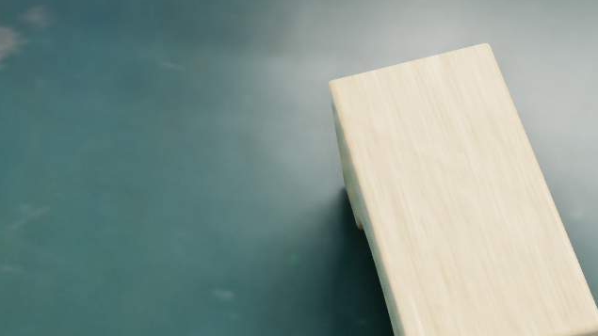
What's the range from the camera to the spot at pixel (510, 113) (cm)? Maybe 22.3 centimeters.
Tell me the distance between the spot at pixel (178, 276) and the natural wood arch block located at (461, 156). Use cm. ~6.0 centimeters
The spot at pixel (181, 195) — depth (cm)? Roughly 25.9 centimeters from the viewpoint.
Estimate how far the spot at pixel (181, 195) lies from the spot at pixel (461, 75) in the physical scene. Use cm. It's about 6.1 centimeters.
What's the depth to the spot at pixel (264, 308) (cm)? Estimated at 24.2 centimeters.
